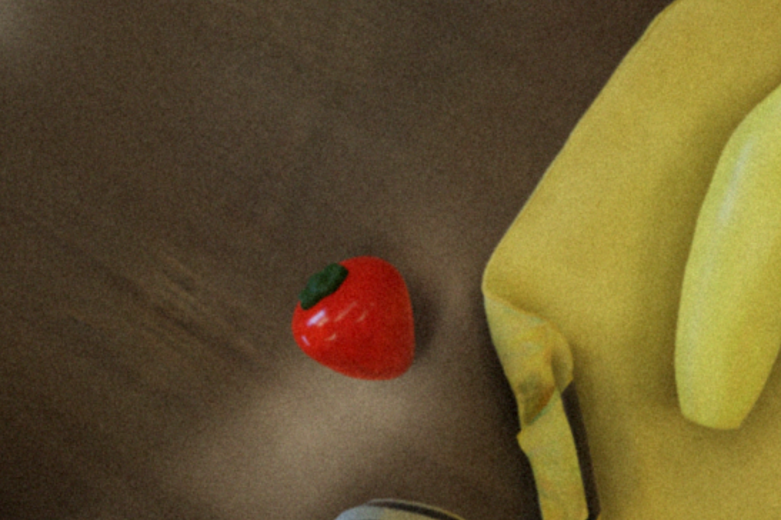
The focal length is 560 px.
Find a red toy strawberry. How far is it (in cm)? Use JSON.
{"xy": [357, 293], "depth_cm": 17.3}
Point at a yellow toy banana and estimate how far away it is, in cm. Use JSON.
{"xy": [776, 149], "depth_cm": 14.1}
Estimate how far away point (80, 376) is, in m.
0.25
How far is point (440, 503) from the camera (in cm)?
21.6
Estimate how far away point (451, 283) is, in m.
0.20
